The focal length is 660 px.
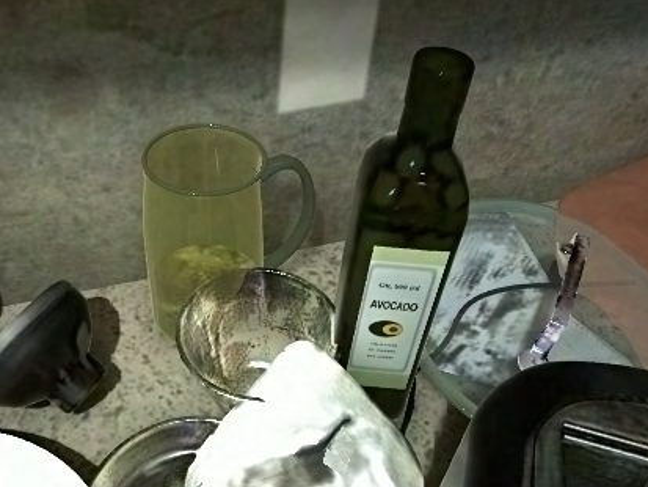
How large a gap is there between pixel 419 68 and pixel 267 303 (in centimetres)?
22.5

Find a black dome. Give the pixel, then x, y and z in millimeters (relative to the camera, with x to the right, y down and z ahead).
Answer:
(54, 355), at (-172, 71, 407)

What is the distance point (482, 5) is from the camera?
495mm

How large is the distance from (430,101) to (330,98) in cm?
18.9

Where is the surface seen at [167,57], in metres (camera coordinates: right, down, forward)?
(-0.104, -0.124, 0.425)

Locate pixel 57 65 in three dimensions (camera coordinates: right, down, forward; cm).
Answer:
(-16.9, -11.3, 40.0)

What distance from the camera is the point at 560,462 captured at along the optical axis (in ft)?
0.834

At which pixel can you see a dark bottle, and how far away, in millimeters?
[421,176], 342 millimeters

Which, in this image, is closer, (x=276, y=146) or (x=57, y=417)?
(x=57, y=417)

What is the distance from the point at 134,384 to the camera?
0.476 metres

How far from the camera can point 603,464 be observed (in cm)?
27.9

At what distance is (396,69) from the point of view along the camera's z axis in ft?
1.656

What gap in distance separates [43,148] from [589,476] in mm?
374

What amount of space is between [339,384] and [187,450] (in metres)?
0.122

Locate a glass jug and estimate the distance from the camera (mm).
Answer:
[206,165], 487 mm

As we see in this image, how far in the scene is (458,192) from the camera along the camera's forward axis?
347mm

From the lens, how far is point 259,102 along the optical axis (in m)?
0.477

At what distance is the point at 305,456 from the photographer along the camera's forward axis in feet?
1.277

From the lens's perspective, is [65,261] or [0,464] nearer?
[0,464]

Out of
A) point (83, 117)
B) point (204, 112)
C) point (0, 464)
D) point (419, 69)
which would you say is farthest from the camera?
point (204, 112)
